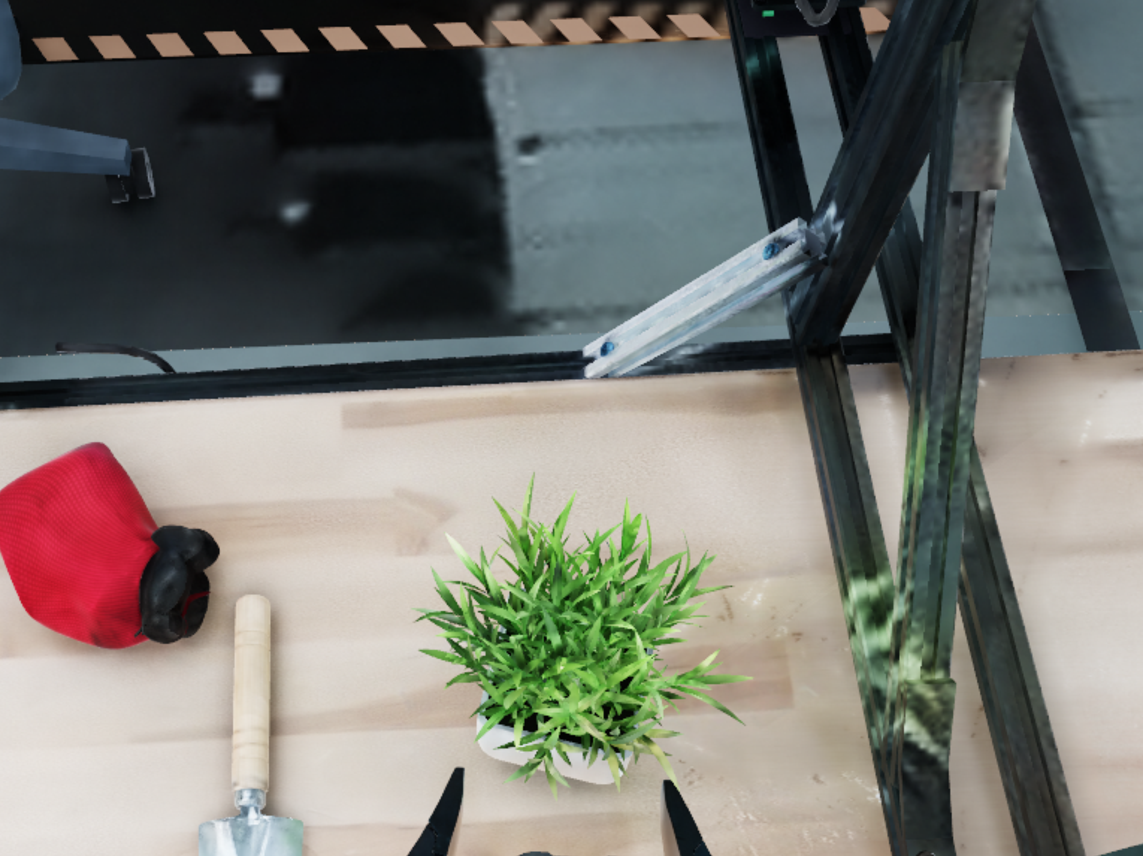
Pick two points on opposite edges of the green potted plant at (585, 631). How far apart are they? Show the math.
Real size ≈ 12.4 cm
Endpoints: (521, 525), (679, 789)
Size in the image = sqrt((679 - 521)^2 + (789 - 525)^2) = 308 px
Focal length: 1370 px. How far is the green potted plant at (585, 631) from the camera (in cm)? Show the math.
Depth = focal length * real size / size in the image = 1370 * 12.4 / 308 = 55.2 cm
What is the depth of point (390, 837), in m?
0.617
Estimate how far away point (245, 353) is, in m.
1.786
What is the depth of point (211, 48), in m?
2.008
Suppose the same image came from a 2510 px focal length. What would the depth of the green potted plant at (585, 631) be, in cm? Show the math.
Depth = focal length * real size / size in the image = 2510 * 12.4 / 308 = 101.1 cm
